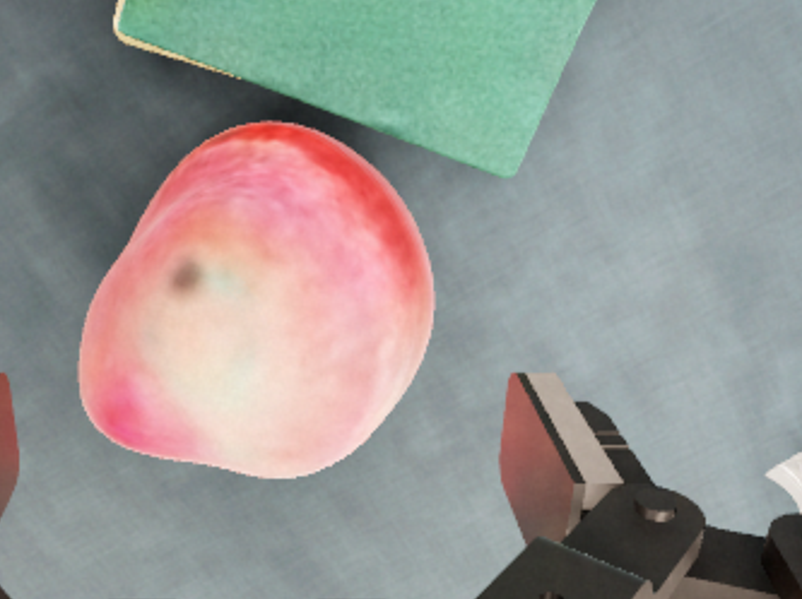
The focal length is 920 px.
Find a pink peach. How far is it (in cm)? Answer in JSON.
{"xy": [280, 277], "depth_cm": 17.5}
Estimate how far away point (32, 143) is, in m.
0.236
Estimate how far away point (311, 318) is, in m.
0.178
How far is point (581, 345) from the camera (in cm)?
25.9
